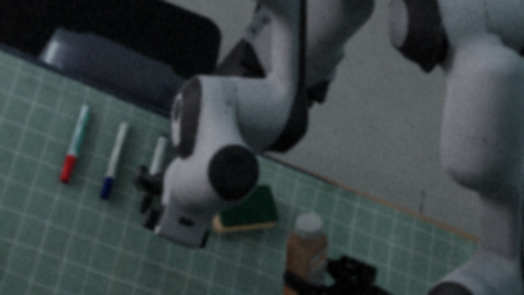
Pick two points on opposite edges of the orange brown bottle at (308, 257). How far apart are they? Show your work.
Physical size ≈ 6.2 cm
Endpoints: (285, 255), (327, 259)
Apparent size = √((327 - 285)² + (259 - 255)²) = 42 px
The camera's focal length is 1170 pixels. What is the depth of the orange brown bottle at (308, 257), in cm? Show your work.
Depth = focal length × physical size / apparent size = 1170 × 6.2 / 42 = 172.7 cm
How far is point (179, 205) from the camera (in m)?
1.590
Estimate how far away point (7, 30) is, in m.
2.146
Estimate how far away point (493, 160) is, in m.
1.489
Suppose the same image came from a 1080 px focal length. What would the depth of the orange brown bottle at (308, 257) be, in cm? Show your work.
Depth = focal length × physical size / apparent size = 1080 × 6.2 / 42 = 159.4 cm
